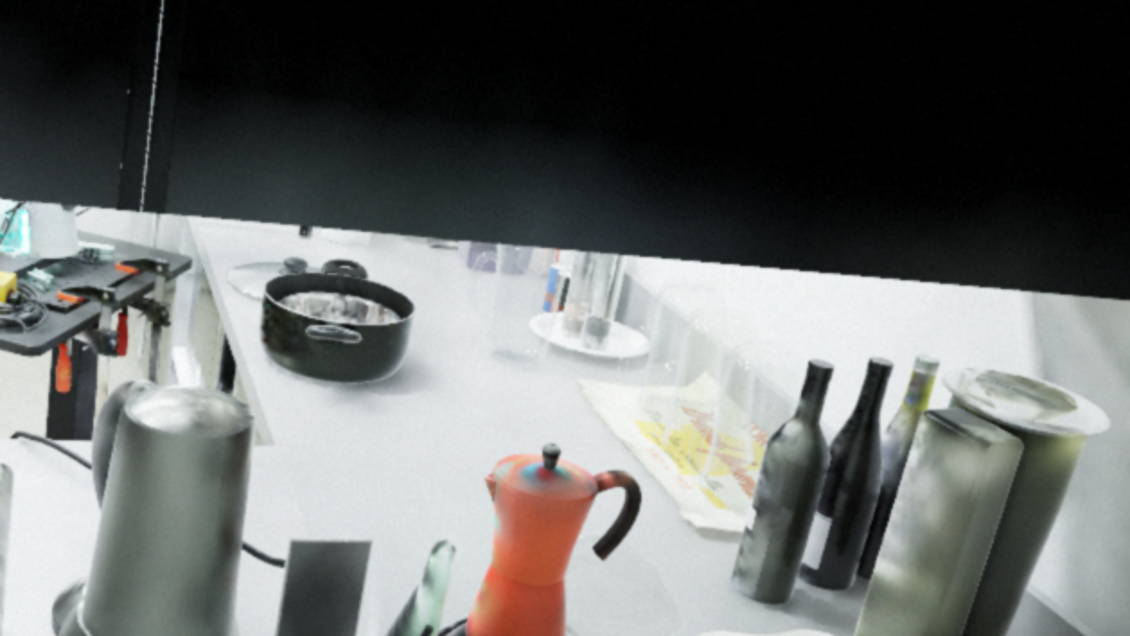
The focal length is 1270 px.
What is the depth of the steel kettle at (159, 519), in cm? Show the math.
Real span ≈ 13.0 cm
Edge pixels: (100, 513), (244, 529)
Span in the image = √((244 − 100)² + (529 − 513)²) = 145 px
Distance from the camera = focal length × real span / span in the image = 1270 × 13.0 / 145 = 113.9 cm
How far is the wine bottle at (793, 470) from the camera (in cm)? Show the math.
Real span ≈ 30.5 cm
Edge pixels: (757, 601), (823, 361)
Span in the image = √((823 − 757)² + (601 − 361)²) = 249 px
Distance from the camera = focal length × real span / span in the image = 1270 × 30.5 / 249 = 155.6 cm
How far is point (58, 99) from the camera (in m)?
0.856
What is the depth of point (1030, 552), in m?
1.329
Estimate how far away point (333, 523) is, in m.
1.541
